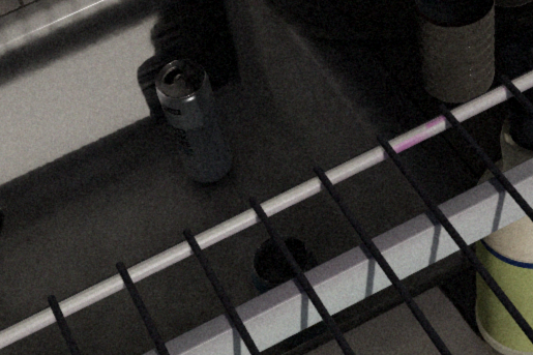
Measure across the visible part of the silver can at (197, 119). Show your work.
Real size ≈ 5.6 cm
Endpoints: (169, 129), (218, 112)
Apparent size = √((218 − 169)² + (129 − 112)²) = 52 px
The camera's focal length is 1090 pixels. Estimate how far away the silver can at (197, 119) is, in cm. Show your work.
Distance = focal length × real size ÷ apparent size = 1090 × 5.6 ÷ 52 = 117.4 cm
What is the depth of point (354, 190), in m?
1.119
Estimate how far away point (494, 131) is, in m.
0.926
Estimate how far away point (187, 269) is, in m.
1.194
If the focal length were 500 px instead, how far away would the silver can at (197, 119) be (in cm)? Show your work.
Distance = focal length × real size ÷ apparent size = 500 × 5.6 ÷ 52 = 53.8 cm
